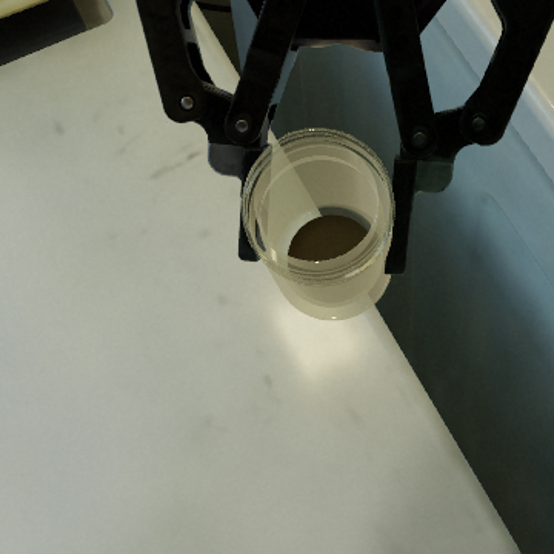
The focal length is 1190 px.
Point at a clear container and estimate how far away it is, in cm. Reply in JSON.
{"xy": [328, 180], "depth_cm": 40.0}
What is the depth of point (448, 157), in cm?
37.7
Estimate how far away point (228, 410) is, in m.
0.571
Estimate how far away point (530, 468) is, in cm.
78.7
